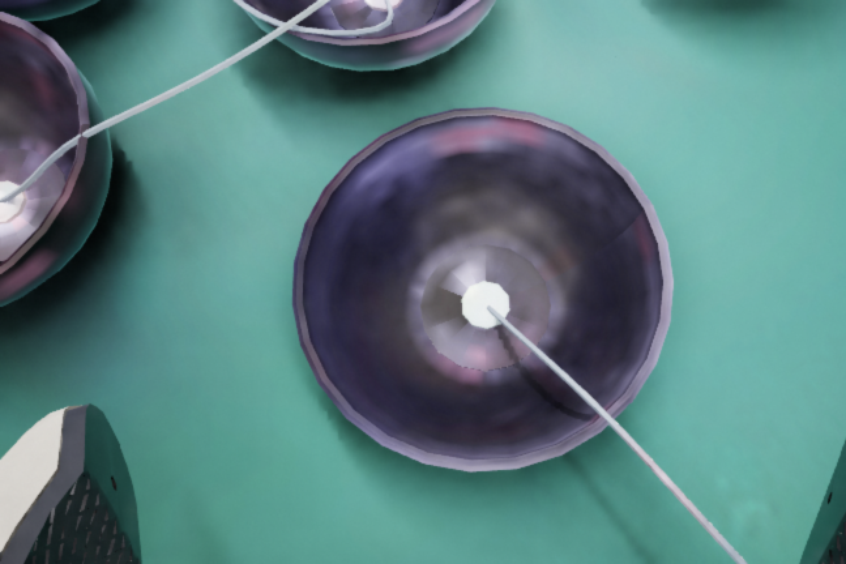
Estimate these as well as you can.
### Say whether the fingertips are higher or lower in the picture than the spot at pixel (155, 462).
higher

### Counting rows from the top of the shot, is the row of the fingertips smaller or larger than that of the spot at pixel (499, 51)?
larger

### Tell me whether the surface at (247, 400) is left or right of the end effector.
left

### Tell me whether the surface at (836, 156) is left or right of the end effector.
right

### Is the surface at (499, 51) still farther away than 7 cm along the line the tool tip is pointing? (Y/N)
Y

